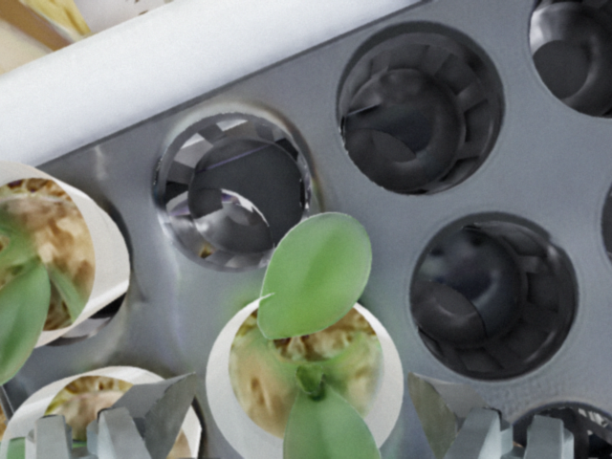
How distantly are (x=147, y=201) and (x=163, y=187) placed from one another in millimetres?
12

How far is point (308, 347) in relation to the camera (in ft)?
0.68

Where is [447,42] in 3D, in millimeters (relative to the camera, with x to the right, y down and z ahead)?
(63, -84, 211)

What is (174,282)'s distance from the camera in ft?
0.70

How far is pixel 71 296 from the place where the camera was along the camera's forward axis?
0.679 ft

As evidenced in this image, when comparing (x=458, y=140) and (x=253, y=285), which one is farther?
(x=458, y=140)

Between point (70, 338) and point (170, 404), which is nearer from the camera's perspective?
point (170, 404)

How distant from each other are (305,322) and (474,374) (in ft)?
0.31

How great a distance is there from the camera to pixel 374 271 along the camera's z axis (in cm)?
21.1

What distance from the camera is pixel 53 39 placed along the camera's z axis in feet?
0.86

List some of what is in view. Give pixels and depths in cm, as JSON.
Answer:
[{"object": "potted seedling", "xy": [308, 313], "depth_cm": 17.9}]

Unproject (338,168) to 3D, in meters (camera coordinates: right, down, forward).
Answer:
(0.014, -0.027, 0.210)

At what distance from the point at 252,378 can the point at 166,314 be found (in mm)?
49

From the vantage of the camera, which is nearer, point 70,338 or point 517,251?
point 70,338

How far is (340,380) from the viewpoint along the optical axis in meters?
0.21

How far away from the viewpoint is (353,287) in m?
0.17

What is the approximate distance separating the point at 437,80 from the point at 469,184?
71mm

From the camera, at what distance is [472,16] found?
206mm
